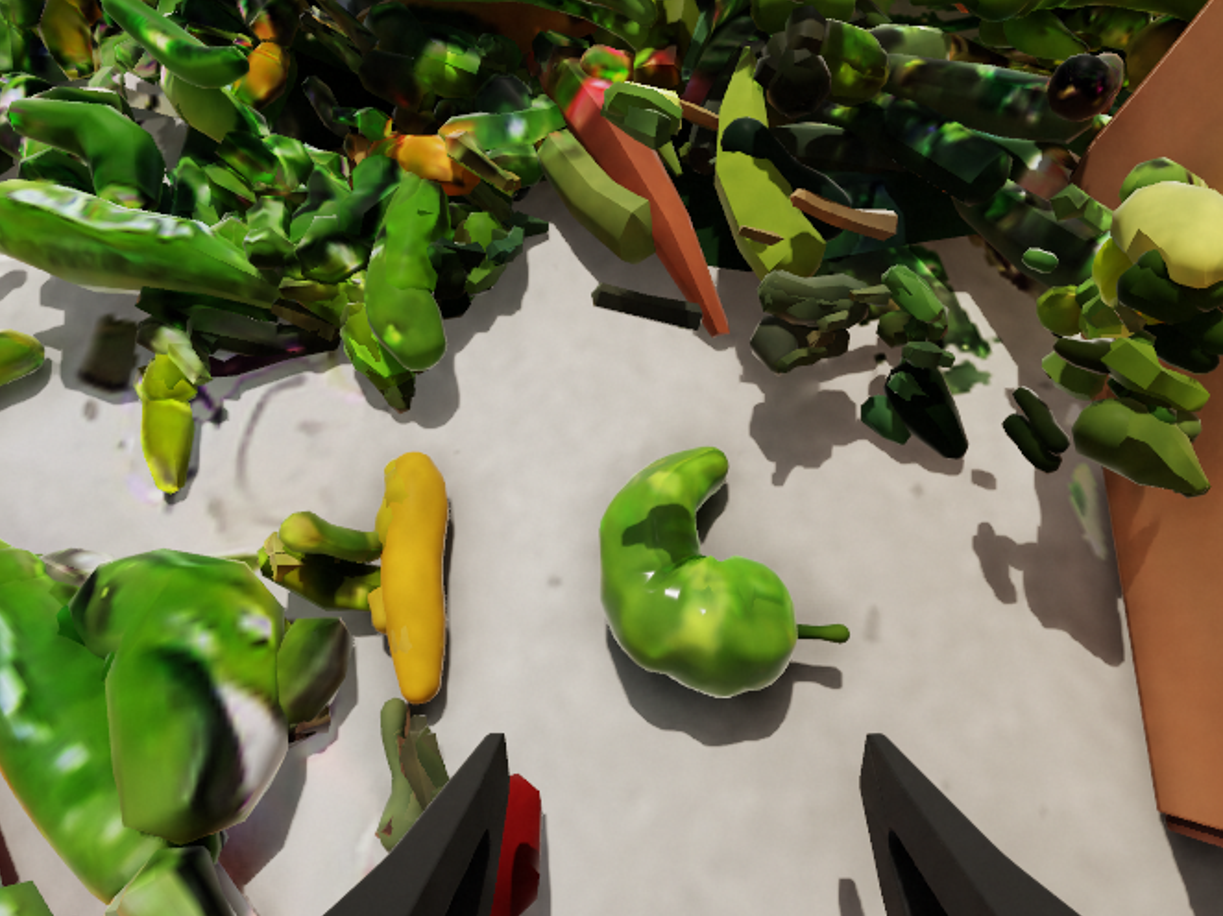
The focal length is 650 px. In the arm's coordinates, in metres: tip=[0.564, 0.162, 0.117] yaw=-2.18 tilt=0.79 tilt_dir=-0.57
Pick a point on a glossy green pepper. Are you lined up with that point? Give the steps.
Glossy green pepper: pixel (747, 639)
Going straight down, the gripper lands at: (685, 738)
Gap right in the image ~ 0.014 m
Gap up in the image ~ 0.022 m
Image right, in the arm's axes = (cos(yaw), sin(yaw)) = (cos(-2.18), sin(-2.18)) = (-0.572, -0.820)
Image up, in the arm's axes = (-sin(yaw), cos(yaw)) = (0.820, -0.572)
Move = gap right * image right + gap up * image up = 0.014 * (-0.572, -0.820) + 0.022 * (0.820, -0.572) = (0.010, -0.024) m
New position = tip + move = (0.564, 0.162) + (0.010, -0.024) = (0.574, 0.138) m
Length of the move = sqrt(0.010**2 + (-0.024)**2) = 0.026 m
Lined up (within 0.02 m)? 0.026 >= 0.02, so no
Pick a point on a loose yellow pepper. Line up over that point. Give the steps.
Loose yellow pepper: pixel (411, 514)
Going straight down, the gripper lands at: (685, 738)
Gap right in the image ~ -0.073 m
Gap up in the image ~ 0.054 m
Image right, in the arm's axes = (cos(yaw), sin(yaw)) = (cos(-2.18), sin(-2.18)) = (-0.572, -0.820)
Image up, in the arm's axes = (-sin(yaw), cos(yaw)) = (0.820, -0.572)
Move = gap right * image right + gap up * image up = -0.073 * (-0.572, -0.820) + 0.054 * (0.820, -0.572) = (0.086, 0.029) m
New position = tip + move = (0.564, 0.162) + (0.086, 0.029) = (0.650, 0.191) m
Length of the move = sqrt(0.086**2 + 0.029**2) = 0.091 m
Already lined up (within 0.02 m)? 0.091 >= 0.02, so no
